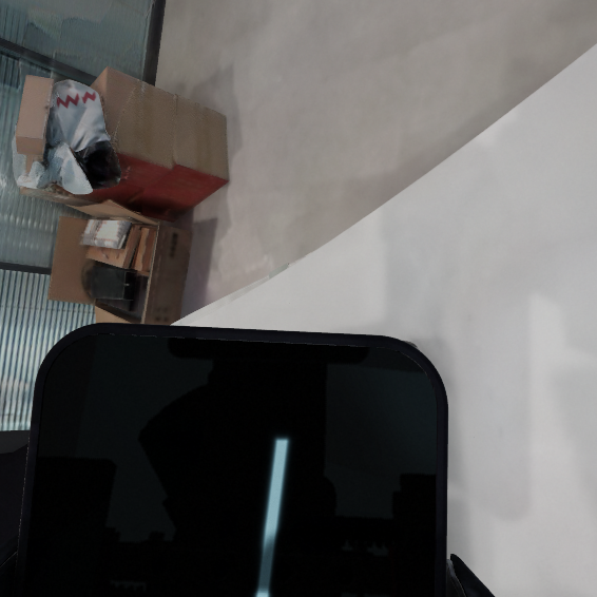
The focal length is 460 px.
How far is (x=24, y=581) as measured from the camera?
0.085 meters

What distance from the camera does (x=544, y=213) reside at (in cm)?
21.8

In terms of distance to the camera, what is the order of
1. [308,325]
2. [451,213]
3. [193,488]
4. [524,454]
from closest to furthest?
[193,488]
[524,454]
[451,213]
[308,325]

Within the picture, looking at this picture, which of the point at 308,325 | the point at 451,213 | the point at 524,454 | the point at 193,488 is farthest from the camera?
the point at 308,325

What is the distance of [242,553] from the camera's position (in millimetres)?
86

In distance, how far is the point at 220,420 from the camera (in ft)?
0.288

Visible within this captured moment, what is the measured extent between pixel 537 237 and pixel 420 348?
83mm

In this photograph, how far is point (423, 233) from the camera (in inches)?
10.40

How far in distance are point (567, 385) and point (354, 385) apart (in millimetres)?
160

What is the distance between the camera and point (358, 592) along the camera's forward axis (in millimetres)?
85

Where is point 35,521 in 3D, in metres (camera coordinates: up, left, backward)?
(-0.042, 0.050, -0.086)

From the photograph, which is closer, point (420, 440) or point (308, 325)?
point (420, 440)

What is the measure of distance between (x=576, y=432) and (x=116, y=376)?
19.6 cm

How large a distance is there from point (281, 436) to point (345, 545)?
0.076ft

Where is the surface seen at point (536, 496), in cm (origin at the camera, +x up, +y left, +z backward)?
(-8.9, -10.7, -21.0)

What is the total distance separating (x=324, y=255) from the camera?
1.050 ft

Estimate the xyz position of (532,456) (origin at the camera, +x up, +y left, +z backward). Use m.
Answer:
(-0.072, -0.106, -0.213)

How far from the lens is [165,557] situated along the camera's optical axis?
3.37 inches

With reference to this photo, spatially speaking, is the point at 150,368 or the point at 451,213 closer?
the point at 150,368

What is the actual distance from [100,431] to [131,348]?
0.017m

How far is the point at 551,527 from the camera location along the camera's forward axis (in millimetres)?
205

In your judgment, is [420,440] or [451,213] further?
[451,213]

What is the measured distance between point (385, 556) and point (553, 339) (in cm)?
16.2
